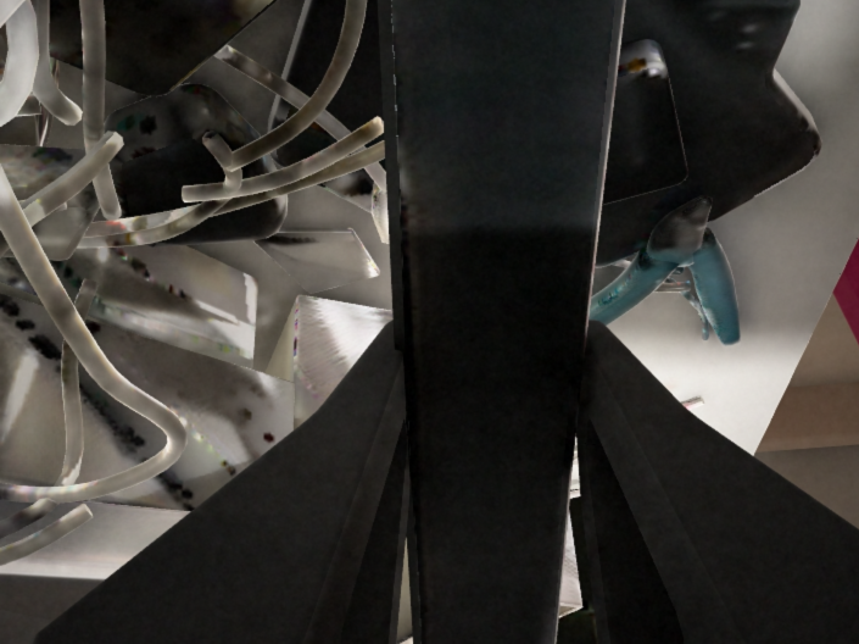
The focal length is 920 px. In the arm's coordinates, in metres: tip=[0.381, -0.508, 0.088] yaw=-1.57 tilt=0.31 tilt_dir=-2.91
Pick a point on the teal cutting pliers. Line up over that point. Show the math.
Teal cutting pliers: at (665, 242)
Spot straight below the gripper: (465, 77)
Offset right in the image ≈ 0.058 m
Offset up in the image ≈ -0.084 m
Image right, in the arm's axes = (cos(yaw), sin(yaw)) = (cos(-1.57), sin(-1.57)) = (0.001, -1.000)
Image up, in the arm's axes = (-sin(yaw), cos(yaw)) = (1.000, 0.001)
Move = offset right · image right + offset up · image up = 0.058 · (0.001, -1.000) + (-0.084) · (1.000, 0.001) = (-0.084, -0.058) m
Target = tip + move = (0.381, -0.508) + (-0.084, -0.058) = (0.297, -0.566) m
Distance to move = √((-0.084)² + (-0.058)²) = 0.102 m
Lined up before moving (within 0.02 m)? 0.102 ≥ 0.02, so no
